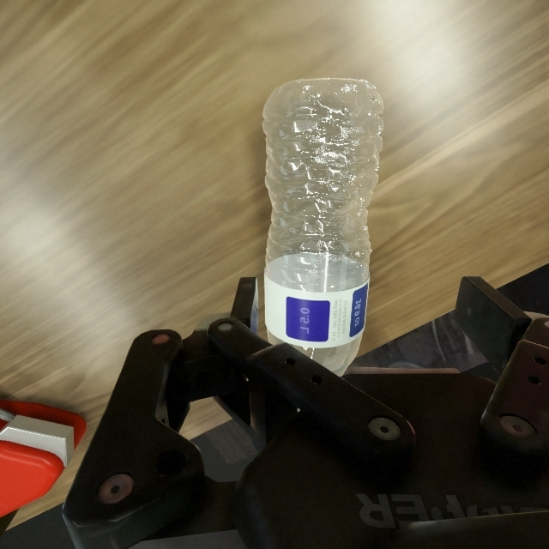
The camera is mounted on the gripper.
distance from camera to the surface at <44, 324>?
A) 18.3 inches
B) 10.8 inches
B) 10.8 inches
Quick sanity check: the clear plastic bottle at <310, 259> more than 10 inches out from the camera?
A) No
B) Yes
A) No
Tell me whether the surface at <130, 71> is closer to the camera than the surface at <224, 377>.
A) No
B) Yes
A) No
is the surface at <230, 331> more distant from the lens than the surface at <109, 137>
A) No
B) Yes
A) No
